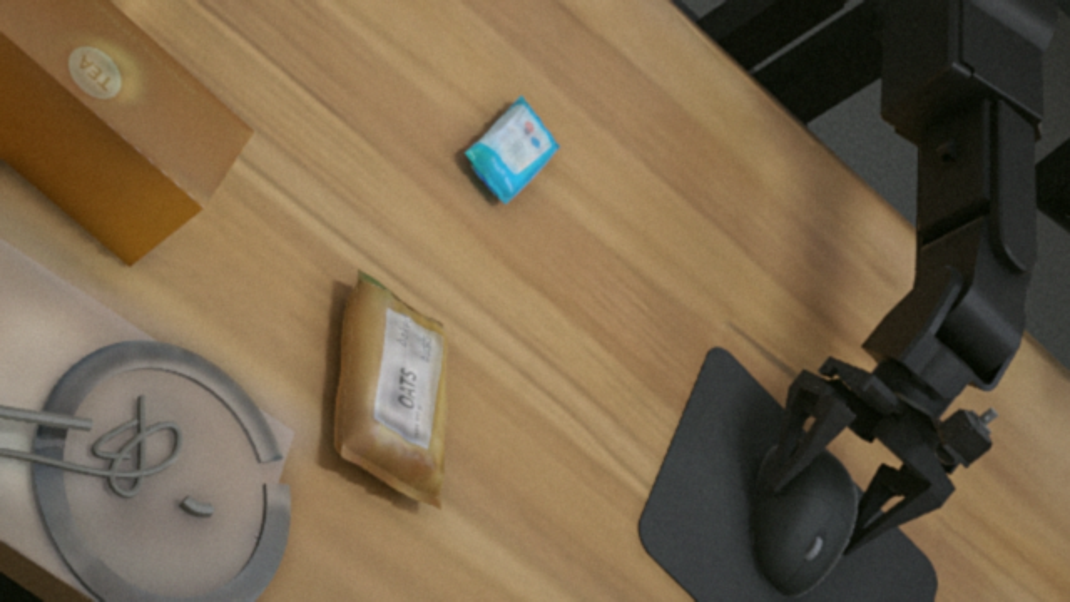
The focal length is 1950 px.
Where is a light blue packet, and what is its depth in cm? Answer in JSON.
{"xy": [499, 164], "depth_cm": 129.1}
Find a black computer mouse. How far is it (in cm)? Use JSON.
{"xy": [810, 542], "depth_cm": 132.2}
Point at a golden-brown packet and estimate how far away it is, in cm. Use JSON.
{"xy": [380, 422], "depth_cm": 110.2}
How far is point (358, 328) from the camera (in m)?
1.134
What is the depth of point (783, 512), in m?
1.325
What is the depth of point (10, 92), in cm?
100.3
